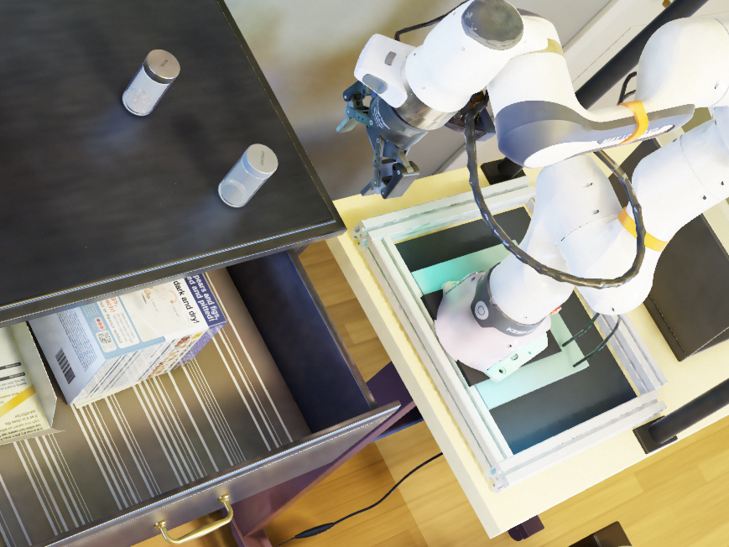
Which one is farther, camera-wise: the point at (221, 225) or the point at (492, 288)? point at (492, 288)
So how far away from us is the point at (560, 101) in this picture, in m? 1.55
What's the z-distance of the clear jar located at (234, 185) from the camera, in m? 1.78
